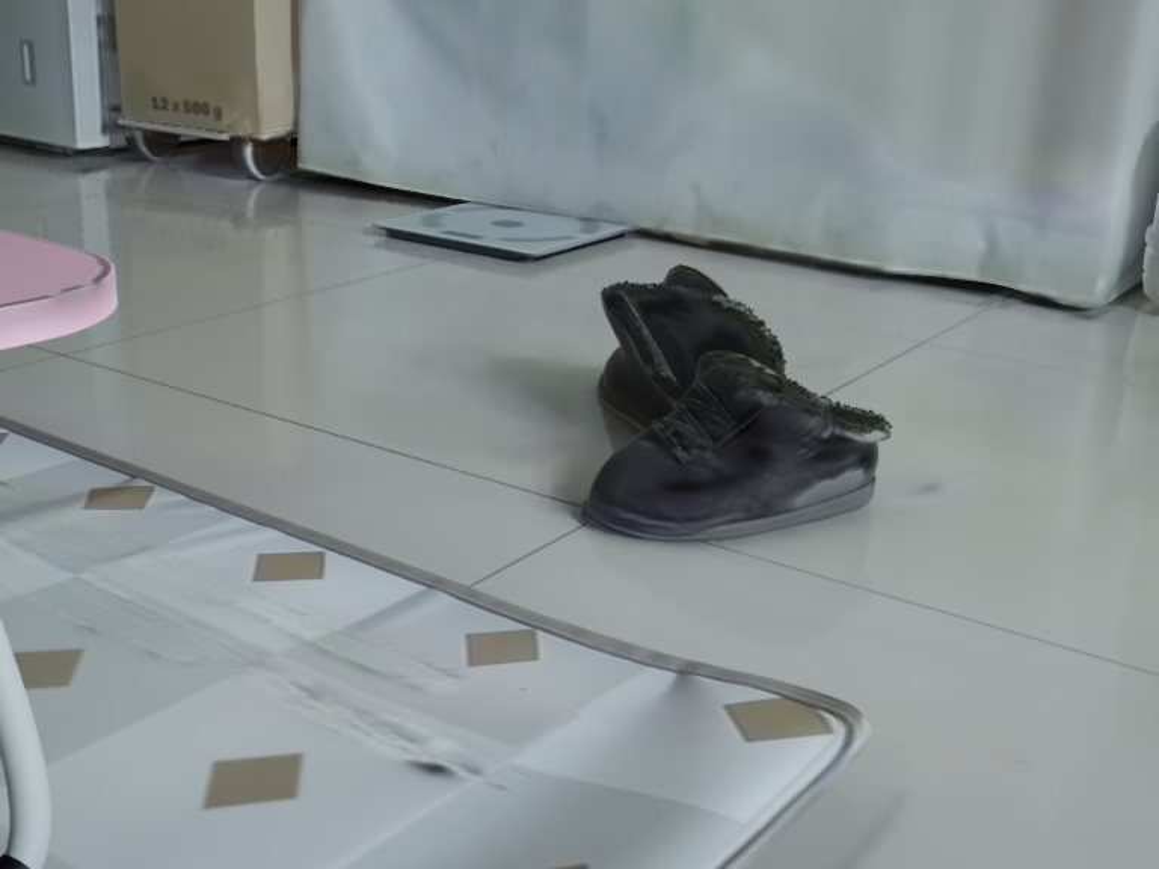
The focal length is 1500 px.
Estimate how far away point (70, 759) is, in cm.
72.3
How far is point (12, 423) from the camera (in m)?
1.18
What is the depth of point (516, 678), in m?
0.81
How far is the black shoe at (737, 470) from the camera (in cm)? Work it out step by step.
Physical span ~ 15.1 cm
Endpoints: (645, 429), (837, 515)
Apparent span = sqrt((837 - 645)**2 + (515 - 429)**2) = 210 px
Distance from the camera = focal length * physical span / apparent span = 1500 * 15.1 / 210 = 107.9 cm
